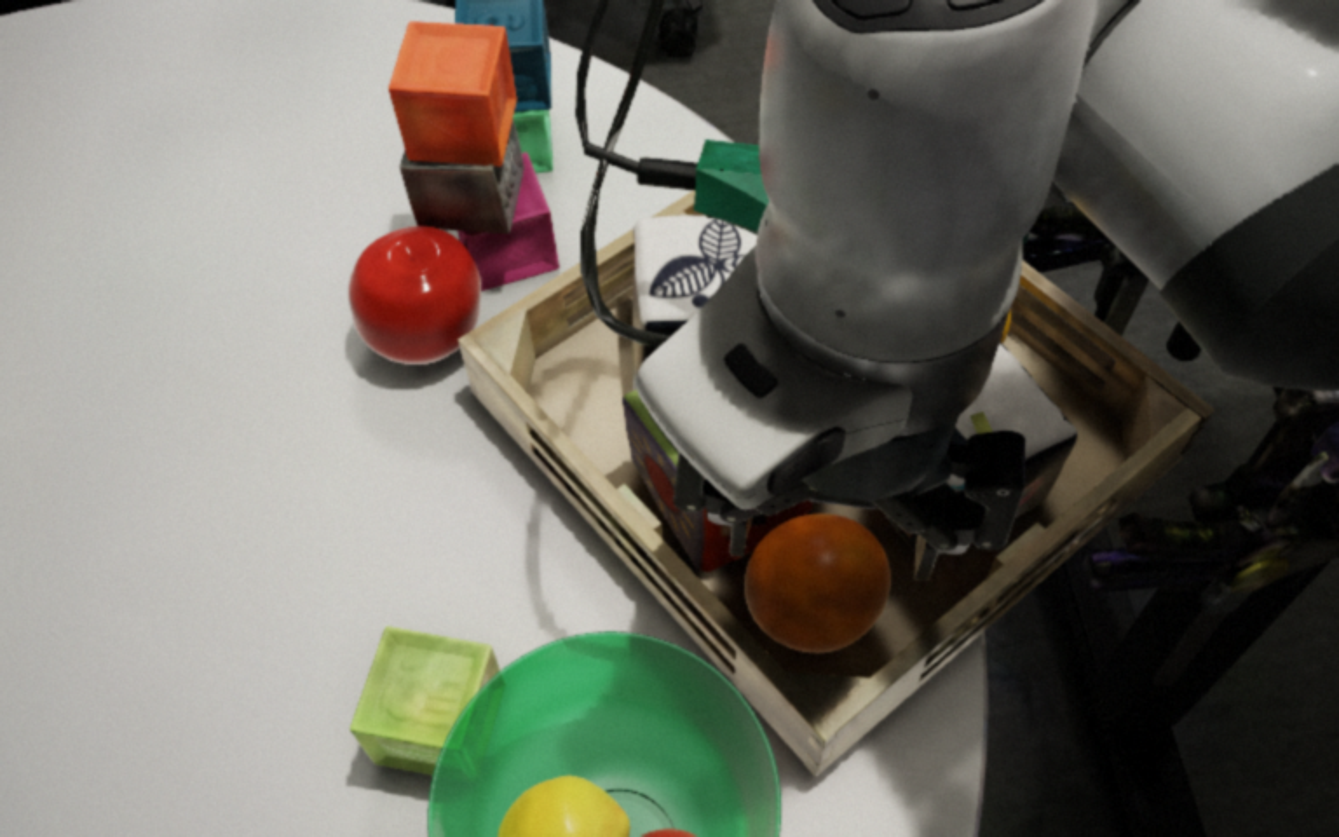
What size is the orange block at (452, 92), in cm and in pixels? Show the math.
True size ≈ 7.4 cm
Endpoints: (448, 161), (457, 24)
Size in the image = √((457 − 448)² + (161 − 24)²) = 137 px
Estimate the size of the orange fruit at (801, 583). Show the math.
True size ≈ 7.2 cm
Endpoints: (744, 583), (890, 583)
Size in the image = 890 − 744 = 146 px
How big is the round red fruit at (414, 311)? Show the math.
True size ≈ 8.0 cm
Endpoints: (414, 226), (414, 364)
Size in the image = 364 − 226 = 138 px
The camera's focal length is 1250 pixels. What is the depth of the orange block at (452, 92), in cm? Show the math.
Depth = focal length × true size / size in the image = 1250 × 7.4 / 137 = 67.5 cm
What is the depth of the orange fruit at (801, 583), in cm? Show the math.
Depth = focal length × true size / size in the image = 1250 × 7.2 / 146 = 61.6 cm
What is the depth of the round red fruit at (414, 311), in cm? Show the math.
Depth = focal length × true size / size in the image = 1250 × 8.0 / 138 = 72.5 cm
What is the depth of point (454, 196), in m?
0.725
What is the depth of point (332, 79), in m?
0.899
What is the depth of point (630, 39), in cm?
200.2
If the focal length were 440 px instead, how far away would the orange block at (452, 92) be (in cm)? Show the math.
Depth = focal length × true size / size in the image = 440 × 7.4 / 137 = 23.8 cm
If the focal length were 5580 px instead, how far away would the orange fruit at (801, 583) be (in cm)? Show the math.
Depth = focal length × true size / size in the image = 5580 × 7.2 / 146 = 275.2 cm
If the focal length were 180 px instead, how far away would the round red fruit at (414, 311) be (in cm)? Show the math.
Depth = focal length × true size / size in the image = 180 × 8.0 / 138 = 10.4 cm
